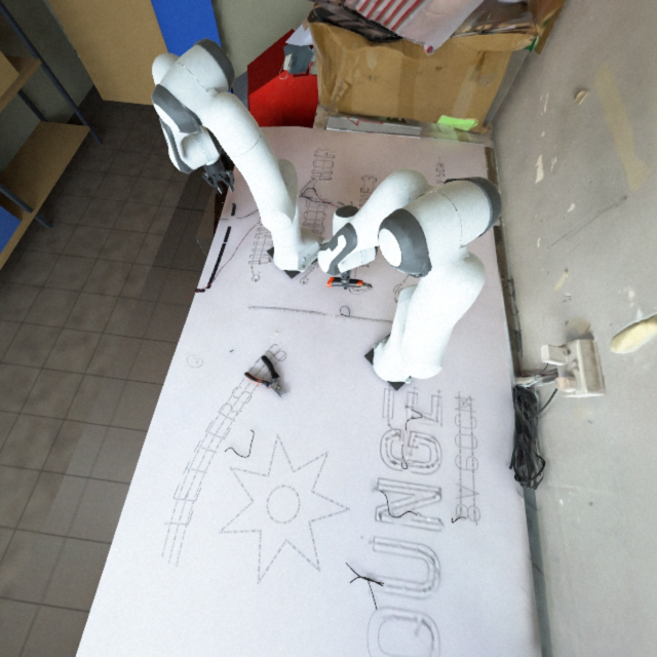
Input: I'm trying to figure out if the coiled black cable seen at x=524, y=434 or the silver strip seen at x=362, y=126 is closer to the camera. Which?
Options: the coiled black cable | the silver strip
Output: the coiled black cable
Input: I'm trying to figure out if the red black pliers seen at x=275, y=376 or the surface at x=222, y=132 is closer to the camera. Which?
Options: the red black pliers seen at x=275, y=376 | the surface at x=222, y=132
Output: the surface at x=222, y=132
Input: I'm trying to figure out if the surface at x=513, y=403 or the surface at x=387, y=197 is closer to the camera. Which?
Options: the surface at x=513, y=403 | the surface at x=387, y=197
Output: the surface at x=387, y=197
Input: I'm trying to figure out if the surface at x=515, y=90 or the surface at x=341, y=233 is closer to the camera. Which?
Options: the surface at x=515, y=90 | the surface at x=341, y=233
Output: the surface at x=341, y=233
